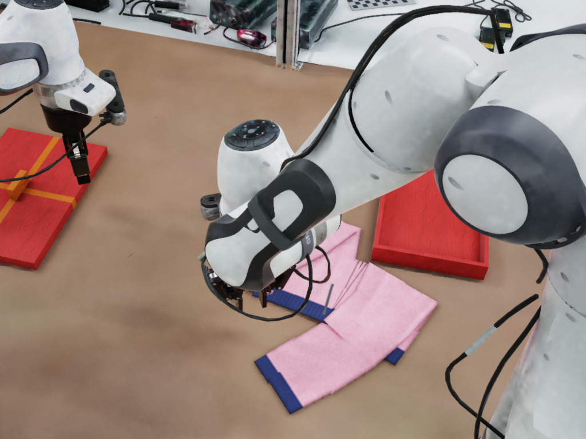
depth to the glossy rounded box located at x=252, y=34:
1.7 meters.
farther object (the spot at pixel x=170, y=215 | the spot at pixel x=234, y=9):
The spot at pixel x=234, y=9.
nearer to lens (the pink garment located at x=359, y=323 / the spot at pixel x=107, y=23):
The pink garment located at x=359, y=323.
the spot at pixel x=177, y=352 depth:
1.2 meters.
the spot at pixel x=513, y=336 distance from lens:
1.2 meters.
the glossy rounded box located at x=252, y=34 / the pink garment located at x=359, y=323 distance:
0.9 meters.
